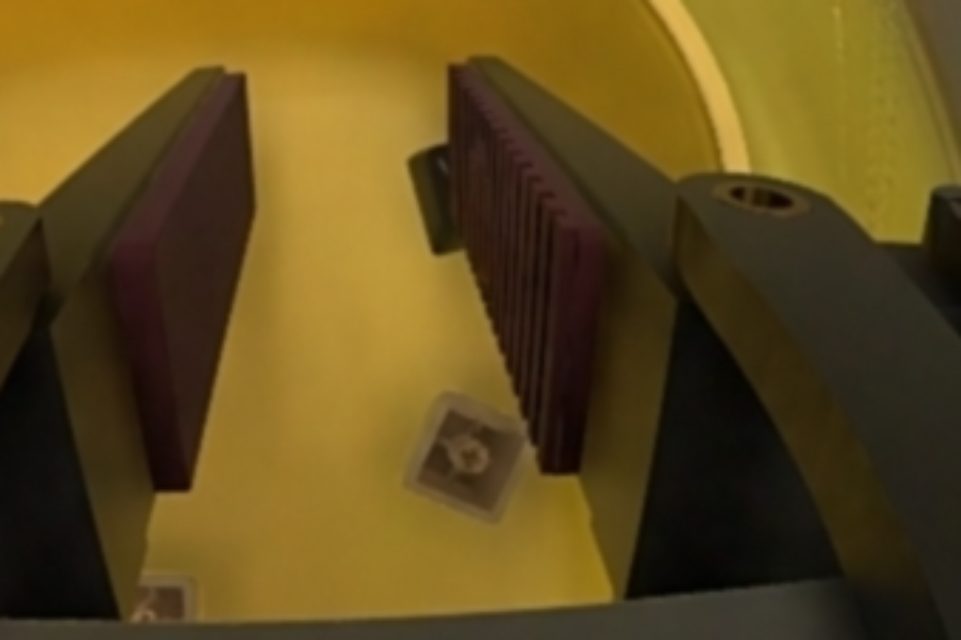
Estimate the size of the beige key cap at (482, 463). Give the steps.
Real size ~ 1.9 cm
Edges: (417, 434), (518, 479)
Size in the image = sqrt((518 - 417)**2 + (479 - 434)**2) = 111 px
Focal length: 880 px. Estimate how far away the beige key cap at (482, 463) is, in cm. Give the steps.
Distance = focal length * real size / size in the image = 880 * 1.9 / 111 = 15.1 cm
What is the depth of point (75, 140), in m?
0.146
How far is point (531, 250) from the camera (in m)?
0.070
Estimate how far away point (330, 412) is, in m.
0.151
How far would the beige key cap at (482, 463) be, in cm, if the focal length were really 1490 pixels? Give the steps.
Distance = focal length * real size / size in the image = 1490 * 1.9 / 111 = 25.5 cm
